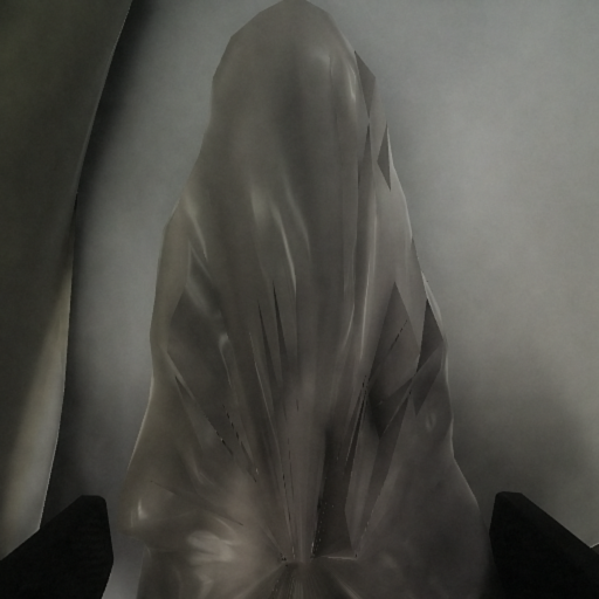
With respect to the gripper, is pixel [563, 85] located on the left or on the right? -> Right
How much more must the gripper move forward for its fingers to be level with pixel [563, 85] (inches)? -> 1.5 inches
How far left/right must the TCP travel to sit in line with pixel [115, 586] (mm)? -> 60 millimetres to the left
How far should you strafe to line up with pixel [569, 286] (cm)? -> 7.6 centimetres to the right
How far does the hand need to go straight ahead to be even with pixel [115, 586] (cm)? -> 2.0 centimetres
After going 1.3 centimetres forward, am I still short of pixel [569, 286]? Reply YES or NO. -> YES
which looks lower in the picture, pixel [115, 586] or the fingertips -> Pixel [115, 586]
